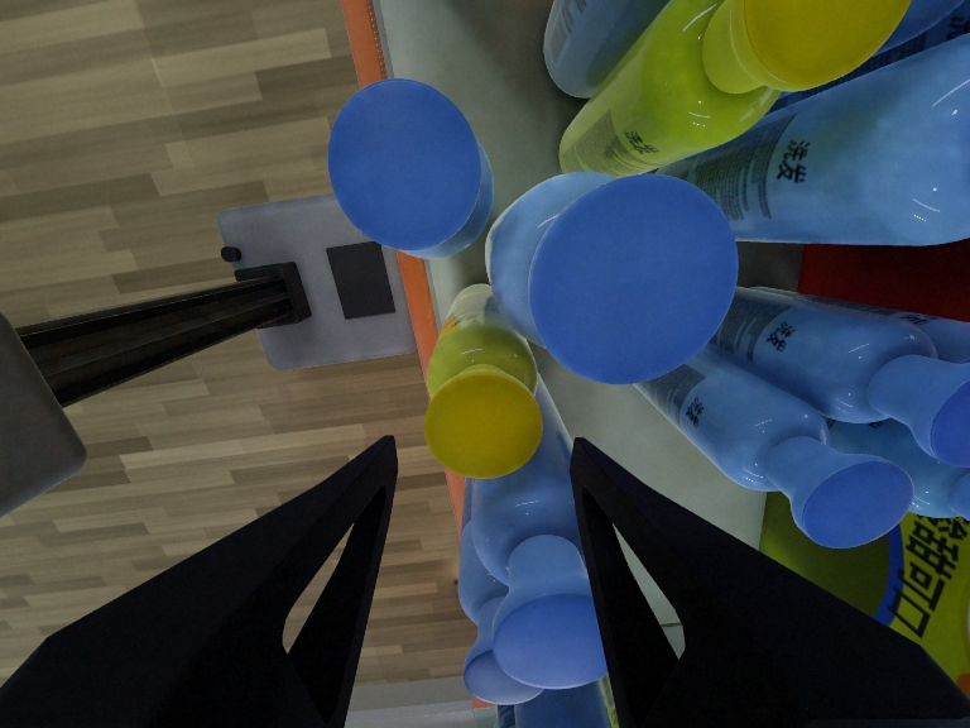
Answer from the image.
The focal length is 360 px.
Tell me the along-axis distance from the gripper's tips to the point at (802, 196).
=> 6.5 centimetres.
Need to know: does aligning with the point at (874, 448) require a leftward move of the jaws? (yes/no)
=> No.
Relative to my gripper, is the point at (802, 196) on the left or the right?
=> Right.
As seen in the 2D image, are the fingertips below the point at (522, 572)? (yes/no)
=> No.
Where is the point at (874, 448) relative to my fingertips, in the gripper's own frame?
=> Right: 20.7 centimetres, then down: 5.1 centimetres, then forward: 5.9 centimetres.
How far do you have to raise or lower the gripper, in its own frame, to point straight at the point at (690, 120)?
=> Up: 9.3 centimetres.
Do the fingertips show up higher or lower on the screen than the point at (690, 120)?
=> Lower.
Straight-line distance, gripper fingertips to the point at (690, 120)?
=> 13.0 centimetres.
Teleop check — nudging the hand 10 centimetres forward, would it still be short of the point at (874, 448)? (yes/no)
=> No.
